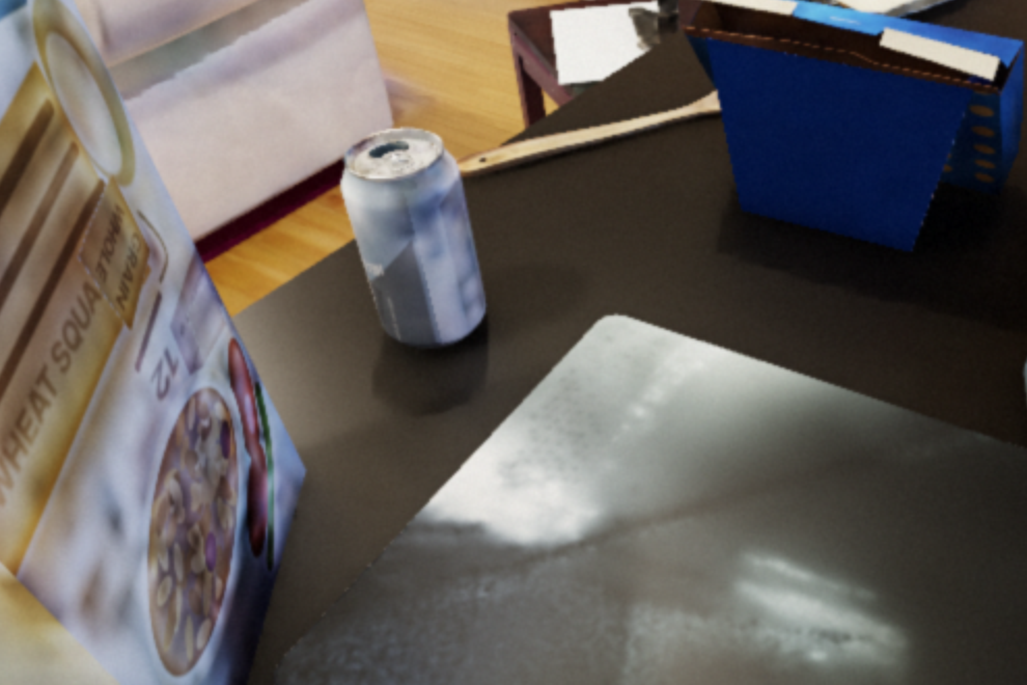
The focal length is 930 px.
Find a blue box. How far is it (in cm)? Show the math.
Pixel: (812, 102)
Endpoints: (718, 100), (1016, 155)
Apparent span = sqrt((1016 - 718)^2 + (155 - 100)^2) = 303 px
Real span ≈ 19.5 cm
Depth = focal length * real span / apparent span = 930 * 19.5 / 303 = 59.9 cm
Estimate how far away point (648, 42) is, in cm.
154.8
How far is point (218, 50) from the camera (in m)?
1.845
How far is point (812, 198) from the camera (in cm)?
62.5
